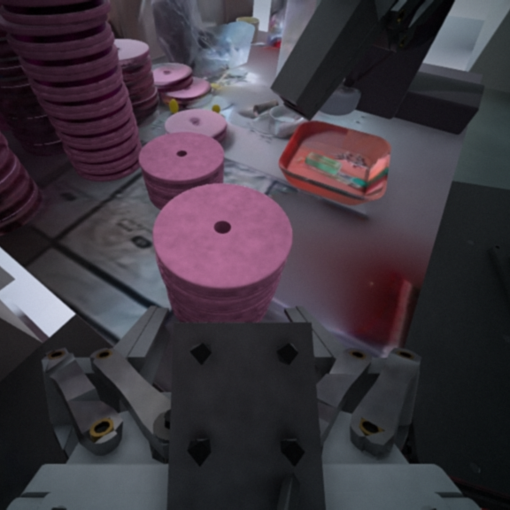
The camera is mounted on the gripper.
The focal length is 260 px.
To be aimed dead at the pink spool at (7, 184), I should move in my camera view up.
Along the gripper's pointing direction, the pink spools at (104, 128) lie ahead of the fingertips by 118 mm.
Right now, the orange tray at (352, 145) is 305 mm from the gripper tips.
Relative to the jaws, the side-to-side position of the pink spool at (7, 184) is 204 mm to the left.
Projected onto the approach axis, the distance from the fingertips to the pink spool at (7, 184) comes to 83 mm.
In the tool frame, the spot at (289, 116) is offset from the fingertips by 101 mm to the right, 208 mm up and 259 mm forward.
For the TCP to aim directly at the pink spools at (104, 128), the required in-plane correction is 124 mm to the left and 153 mm up.
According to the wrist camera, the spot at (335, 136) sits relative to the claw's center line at 166 mm up.
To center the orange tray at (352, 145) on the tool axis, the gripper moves 174 mm to the right and 153 mm up.
